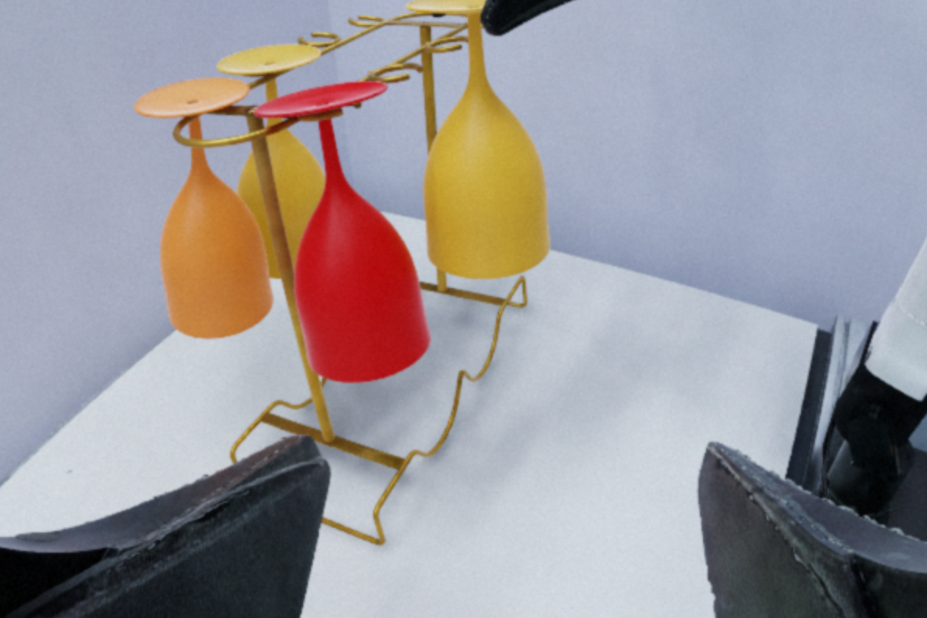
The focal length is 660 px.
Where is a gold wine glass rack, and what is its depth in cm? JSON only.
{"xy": [276, 226], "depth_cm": 40.0}
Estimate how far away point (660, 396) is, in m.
0.632
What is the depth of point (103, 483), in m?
0.570
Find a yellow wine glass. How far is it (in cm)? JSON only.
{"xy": [475, 193], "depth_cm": 36.9}
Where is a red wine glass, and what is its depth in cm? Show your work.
Position in the image: (369, 333)
Edges: (295, 261), (402, 238)
Size in pixels = sqrt((402 - 295)^2 + (261 - 238)^2) = 109 px
Actual size: about 6.5 cm
Distance from the camera = focal length * actual size / size in pixels = 660 * 6.5 / 109 = 39.4 cm
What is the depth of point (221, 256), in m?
0.403
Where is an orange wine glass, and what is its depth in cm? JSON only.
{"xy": [223, 277], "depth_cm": 41.0}
